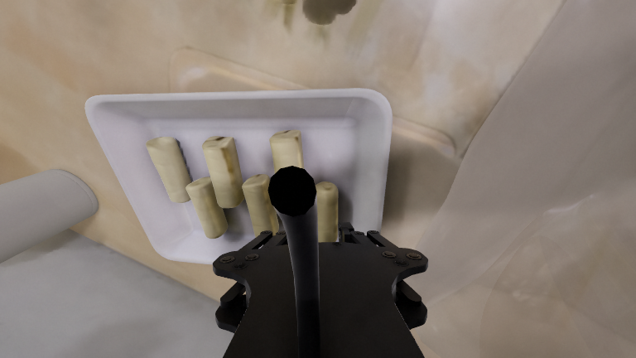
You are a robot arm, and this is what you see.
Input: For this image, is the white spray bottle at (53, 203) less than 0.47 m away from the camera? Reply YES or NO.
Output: YES
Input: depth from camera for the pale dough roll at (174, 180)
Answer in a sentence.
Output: Its depth is about 0.195 m.
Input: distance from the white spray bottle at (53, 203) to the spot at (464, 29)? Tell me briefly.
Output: Just about 0.401 m.
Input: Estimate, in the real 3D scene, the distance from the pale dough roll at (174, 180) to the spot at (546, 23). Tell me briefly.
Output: About 0.302 m, straight-line.
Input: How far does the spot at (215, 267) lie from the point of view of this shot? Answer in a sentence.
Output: The depth is 0.081 m.
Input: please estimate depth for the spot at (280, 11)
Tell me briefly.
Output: Around 0.142 m.
